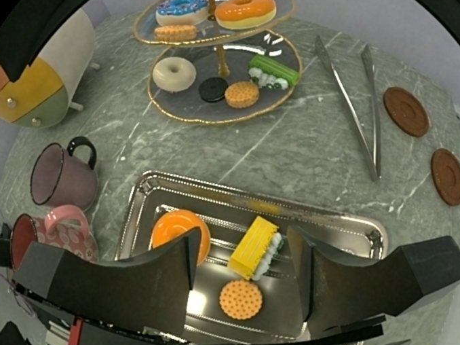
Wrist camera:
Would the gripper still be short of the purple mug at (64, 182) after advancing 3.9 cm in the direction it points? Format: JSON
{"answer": true}
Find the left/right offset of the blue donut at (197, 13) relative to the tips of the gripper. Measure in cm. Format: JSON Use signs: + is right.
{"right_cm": -5.6}
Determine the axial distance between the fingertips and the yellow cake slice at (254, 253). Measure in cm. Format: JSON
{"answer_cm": 1.0}
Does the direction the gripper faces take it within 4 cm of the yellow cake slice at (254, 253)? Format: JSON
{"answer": false}
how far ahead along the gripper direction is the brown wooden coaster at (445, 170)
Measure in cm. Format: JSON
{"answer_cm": 11.8}
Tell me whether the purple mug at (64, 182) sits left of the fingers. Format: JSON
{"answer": true}
